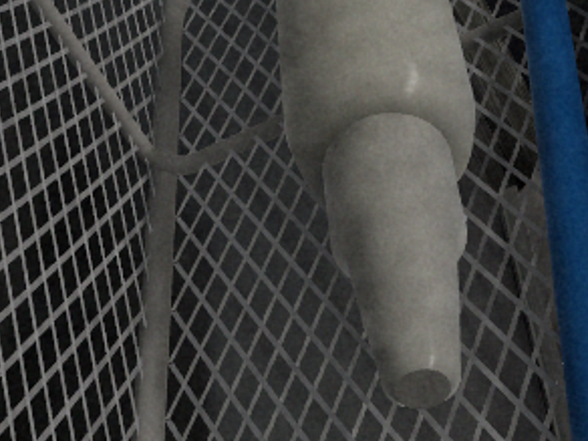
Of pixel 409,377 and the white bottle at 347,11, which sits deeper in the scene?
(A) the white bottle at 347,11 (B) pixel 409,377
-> A
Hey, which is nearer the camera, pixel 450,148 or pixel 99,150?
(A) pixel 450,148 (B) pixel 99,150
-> A
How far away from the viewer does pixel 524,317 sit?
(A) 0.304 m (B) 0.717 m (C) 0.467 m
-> B
